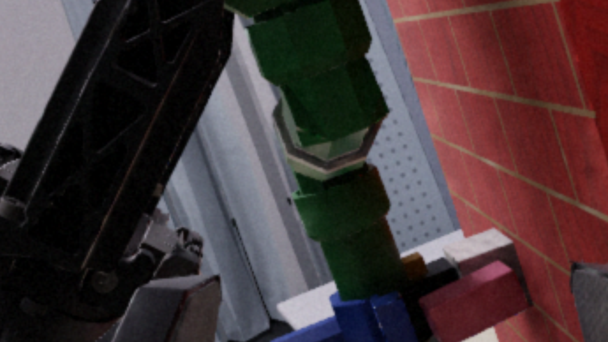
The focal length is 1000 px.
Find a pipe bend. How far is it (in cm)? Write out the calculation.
Position in the image: (330, 78)
Edge pixels: (280, 96), (369, 64)
Size in the image = √((369 - 280)² + (96 - 64)²) = 95 px
Physical size ≈ 2.3 cm
Distance from the camera = focal length × physical size / size in the image = 1000 × 2.3 / 95 = 24.2 cm
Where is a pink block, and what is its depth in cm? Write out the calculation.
Position in the image: (473, 305)
Edge pixels: (430, 325), (518, 282)
Size in the image = √((518 - 430)² + (325 - 282)²) = 98 px
Physical size ≈ 3.0 cm
Distance from the camera = focal length × physical size / size in the image = 1000 × 3.0 / 98 = 30.6 cm
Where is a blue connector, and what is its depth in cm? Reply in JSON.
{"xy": [372, 335], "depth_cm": 31.1}
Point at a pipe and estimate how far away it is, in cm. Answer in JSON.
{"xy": [341, 226], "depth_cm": 30.6}
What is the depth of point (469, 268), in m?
0.314
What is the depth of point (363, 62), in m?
0.244
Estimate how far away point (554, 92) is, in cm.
21.6
